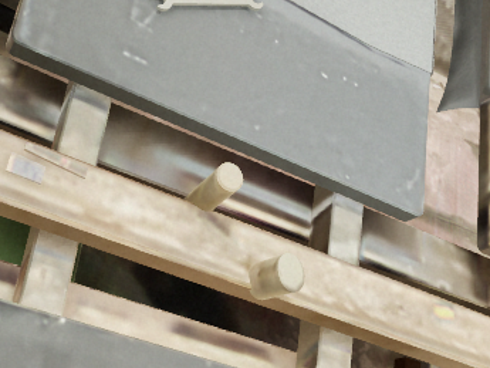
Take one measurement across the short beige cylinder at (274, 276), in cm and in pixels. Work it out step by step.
Physical size ≈ 4.3 cm
Endpoints: (250, 282), (303, 269)
Size in pixels = √((303 - 250)² + (282 - 269)²) = 55 px
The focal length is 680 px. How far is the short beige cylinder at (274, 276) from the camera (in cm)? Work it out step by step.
Distance = focal length × physical size / size in pixels = 680 × 4.3 / 55 = 53.2 cm
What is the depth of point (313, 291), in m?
0.560
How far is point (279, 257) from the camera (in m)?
0.507
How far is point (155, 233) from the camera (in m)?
0.512
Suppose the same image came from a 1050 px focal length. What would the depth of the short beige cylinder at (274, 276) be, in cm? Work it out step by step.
Distance = focal length × physical size / size in pixels = 1050 × 4.3 / 55 = 82.1 cm
